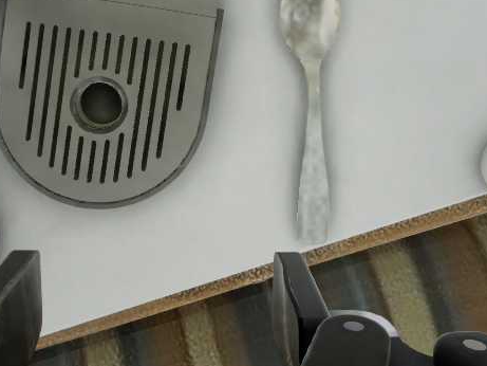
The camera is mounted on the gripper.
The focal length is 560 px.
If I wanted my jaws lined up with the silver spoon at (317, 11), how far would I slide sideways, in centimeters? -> Best guess: 7.5 cm right.
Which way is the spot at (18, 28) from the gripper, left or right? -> Pretty sure it's left.
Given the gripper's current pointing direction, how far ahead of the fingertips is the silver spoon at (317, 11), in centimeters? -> 15.4 cm.
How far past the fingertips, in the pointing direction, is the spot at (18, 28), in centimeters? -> Close to 12.9 cm.
